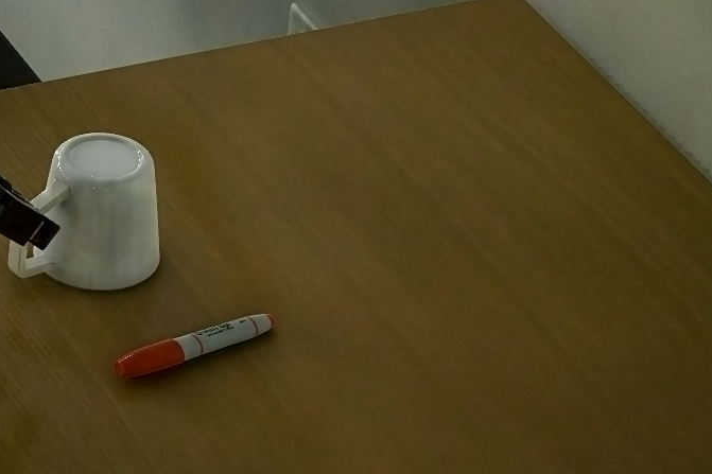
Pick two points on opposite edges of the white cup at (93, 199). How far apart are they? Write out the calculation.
True size ≈ 11.9 cm
Edge pixels: (77, 288), (106, 133)
Apparent size = √((106 - 77)² + (288 - 133)²) = 158 px
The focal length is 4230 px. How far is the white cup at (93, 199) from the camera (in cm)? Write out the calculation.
Distance = focal length × true size / apparent size = 4230 × 11.9 / 158 = 318.6 cm
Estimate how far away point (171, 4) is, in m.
4.244
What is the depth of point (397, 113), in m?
3.396
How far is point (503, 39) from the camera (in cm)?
350.5
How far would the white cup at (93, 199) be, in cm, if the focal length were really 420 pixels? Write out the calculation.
Distance = focal length × true size / apparent size = 420 × 11.9 / 158 = 31.6 cm
